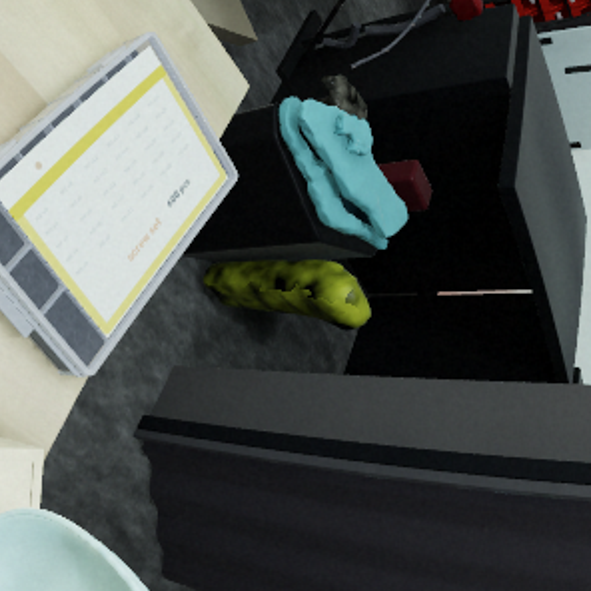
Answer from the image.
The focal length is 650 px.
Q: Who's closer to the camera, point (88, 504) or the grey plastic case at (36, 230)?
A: The grey plastic case at (36, 230).
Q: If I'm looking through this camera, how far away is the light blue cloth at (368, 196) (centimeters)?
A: 142.8 centimeters.
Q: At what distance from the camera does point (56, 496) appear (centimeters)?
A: 132.3 centimeters.
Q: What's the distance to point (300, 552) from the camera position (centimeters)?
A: 131.3 centimeters.
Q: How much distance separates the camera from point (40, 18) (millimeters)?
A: 367 millimeters.
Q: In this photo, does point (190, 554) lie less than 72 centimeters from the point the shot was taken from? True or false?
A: False.
